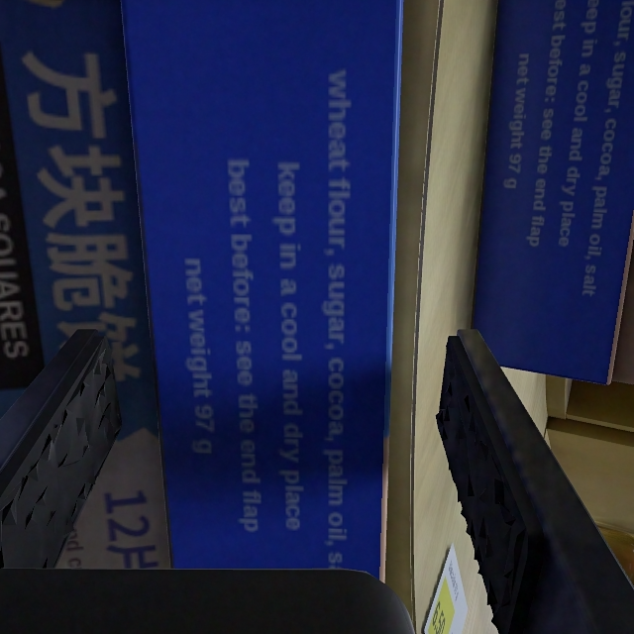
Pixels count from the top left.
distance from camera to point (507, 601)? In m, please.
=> ~0.082 meters
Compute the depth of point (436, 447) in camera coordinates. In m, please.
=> ~0.201 meters
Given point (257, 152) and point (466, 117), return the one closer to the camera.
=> Point (257, 152)
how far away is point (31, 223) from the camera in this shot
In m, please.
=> ~0.131 meters
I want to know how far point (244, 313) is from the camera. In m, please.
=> ~0.115 meters
